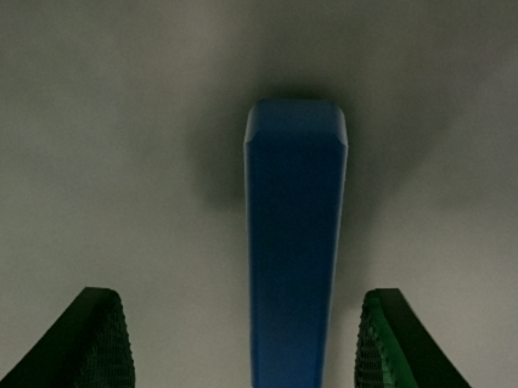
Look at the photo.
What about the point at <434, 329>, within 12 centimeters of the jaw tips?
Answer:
Yes
